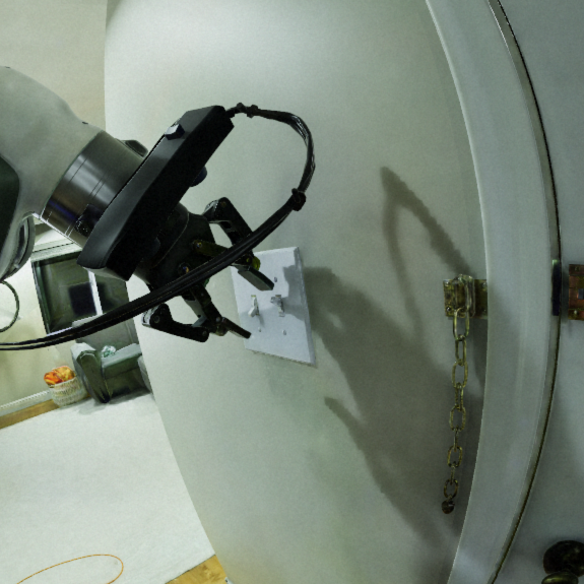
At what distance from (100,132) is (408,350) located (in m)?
0.302

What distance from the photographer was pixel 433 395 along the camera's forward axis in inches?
9.94

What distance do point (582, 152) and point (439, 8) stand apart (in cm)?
13.5

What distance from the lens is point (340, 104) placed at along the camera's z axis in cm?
26.0

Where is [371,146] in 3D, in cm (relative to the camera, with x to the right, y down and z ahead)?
(6.4, -11.9, 25.0)

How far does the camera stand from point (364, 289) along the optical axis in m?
0.288

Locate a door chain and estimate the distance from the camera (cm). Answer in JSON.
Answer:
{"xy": [448, 509], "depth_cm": 23.2}

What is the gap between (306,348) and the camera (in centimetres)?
35.2

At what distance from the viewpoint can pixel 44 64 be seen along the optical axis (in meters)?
0.945

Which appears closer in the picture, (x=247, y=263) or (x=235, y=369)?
(x=247, y=263)

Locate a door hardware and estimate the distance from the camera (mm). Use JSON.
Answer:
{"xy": [478, 292], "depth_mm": 210}

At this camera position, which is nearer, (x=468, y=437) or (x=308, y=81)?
(x=468, y=437)

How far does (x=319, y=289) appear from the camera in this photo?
12.88 inches

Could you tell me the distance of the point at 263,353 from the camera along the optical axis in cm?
41.9

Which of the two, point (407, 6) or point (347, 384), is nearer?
point (407, 6)

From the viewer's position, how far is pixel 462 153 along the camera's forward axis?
0.199 m

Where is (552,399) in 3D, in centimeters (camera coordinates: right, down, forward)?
(18.7, 7.2, 18.0)

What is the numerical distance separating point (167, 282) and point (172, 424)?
0.693 metres

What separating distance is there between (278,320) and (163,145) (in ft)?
0.768
